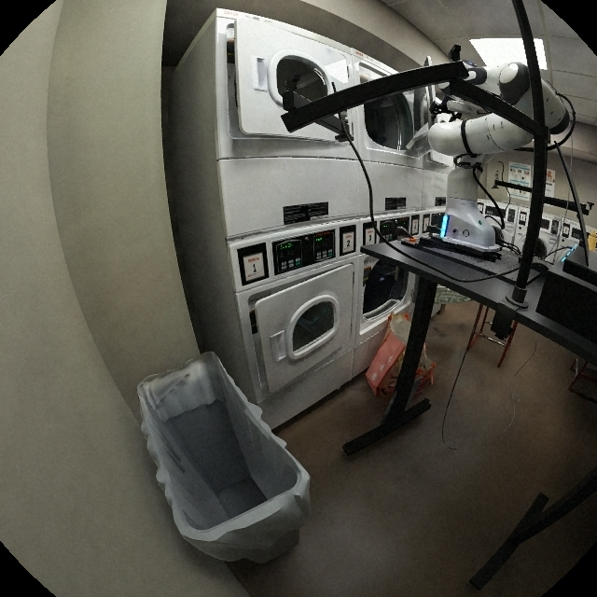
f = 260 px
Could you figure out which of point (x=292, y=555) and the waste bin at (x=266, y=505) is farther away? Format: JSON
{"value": "point (x=292, y=555)"}

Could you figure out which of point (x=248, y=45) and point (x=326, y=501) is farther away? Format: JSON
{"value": "point (x=326, y=501)"}

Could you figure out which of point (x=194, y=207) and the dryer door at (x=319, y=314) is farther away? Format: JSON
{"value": "dryer door at (x=319, y=314)"}

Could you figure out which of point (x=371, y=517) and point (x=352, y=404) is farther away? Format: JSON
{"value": "point (x=352, y=404)"}

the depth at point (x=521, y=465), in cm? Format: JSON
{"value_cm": 89.3}

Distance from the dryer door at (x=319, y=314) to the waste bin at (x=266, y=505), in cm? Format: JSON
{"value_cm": 89.3}

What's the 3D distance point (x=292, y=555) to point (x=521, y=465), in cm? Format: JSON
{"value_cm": 129.9}

